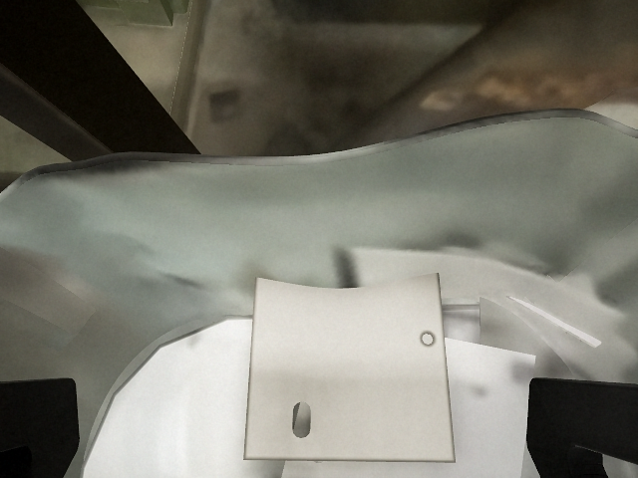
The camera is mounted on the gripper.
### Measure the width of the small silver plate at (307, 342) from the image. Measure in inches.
3

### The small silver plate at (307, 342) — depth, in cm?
17

